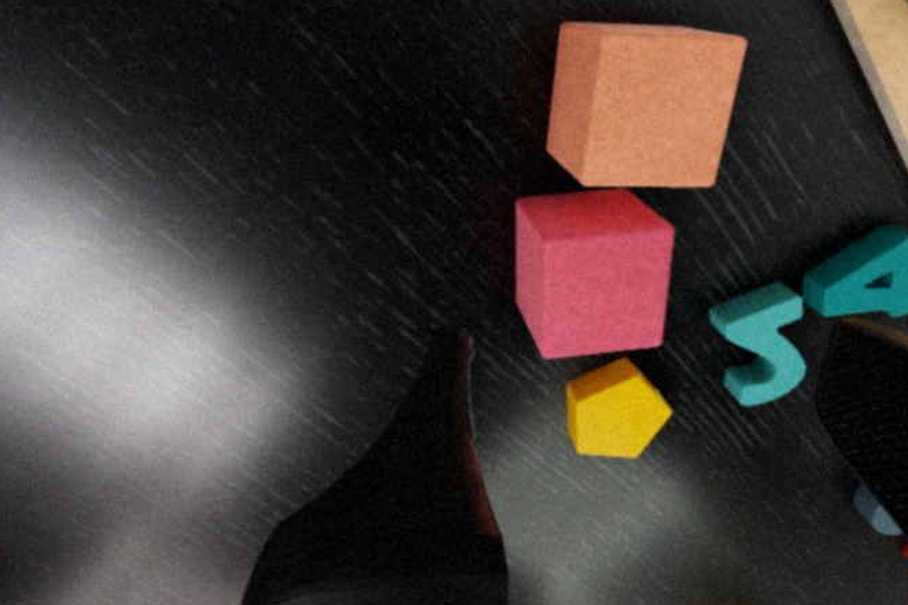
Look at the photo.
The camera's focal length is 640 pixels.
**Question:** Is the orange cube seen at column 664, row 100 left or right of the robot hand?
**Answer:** right

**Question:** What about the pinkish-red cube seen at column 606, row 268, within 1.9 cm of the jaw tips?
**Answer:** Nope

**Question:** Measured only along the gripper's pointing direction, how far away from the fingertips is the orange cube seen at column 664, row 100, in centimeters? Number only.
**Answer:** 4.7

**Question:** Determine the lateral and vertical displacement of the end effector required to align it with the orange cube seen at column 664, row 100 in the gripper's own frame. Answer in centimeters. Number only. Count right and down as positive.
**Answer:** (1.4, -4.0)

